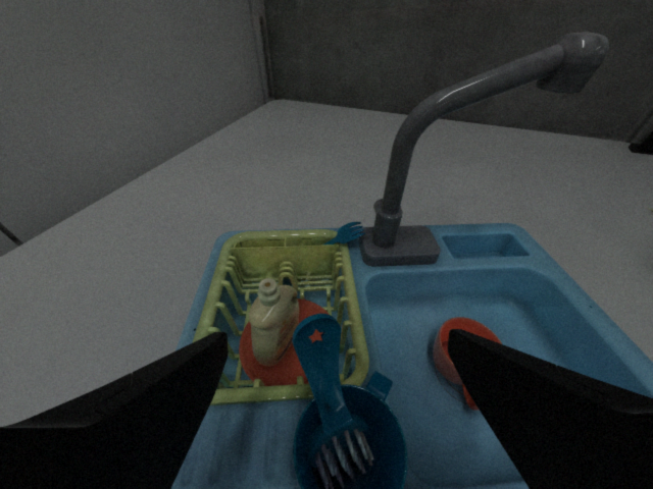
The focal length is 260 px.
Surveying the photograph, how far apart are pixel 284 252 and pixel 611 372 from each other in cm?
31.4

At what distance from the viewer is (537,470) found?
67mm

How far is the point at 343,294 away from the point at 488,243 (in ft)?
0.649

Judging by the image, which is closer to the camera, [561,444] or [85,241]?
[561,444]

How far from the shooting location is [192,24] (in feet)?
2.108

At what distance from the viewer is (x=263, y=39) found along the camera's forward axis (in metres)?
0.912

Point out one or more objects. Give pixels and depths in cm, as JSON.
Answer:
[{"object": "pale bottle", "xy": [279, 337], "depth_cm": 22.7}, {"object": "yellow green dish basket", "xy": [260, 251], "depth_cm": 29.4}, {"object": "grey toy tap", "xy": [400, 243], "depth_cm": 28.7}, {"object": "blue utensil", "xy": [322, 442], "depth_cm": 13.9}, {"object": "blue fork", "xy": [344, 236], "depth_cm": 29.6}]

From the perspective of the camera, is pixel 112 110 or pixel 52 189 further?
pixel 112 110

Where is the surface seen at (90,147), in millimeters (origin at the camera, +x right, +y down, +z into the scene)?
(-453, -187, 504)

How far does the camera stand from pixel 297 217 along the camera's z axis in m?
0.504

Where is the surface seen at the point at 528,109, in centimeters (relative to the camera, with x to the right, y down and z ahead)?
(62.4, -41.8, 81.4)

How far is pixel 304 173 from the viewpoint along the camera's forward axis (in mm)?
626

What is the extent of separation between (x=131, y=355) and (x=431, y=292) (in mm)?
362

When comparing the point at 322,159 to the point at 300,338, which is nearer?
the point at 300,338

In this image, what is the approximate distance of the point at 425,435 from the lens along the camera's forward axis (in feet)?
0.731

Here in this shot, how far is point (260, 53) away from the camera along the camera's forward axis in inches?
36.03

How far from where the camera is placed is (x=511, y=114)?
2.743 feet

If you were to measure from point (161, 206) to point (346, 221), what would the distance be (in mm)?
369
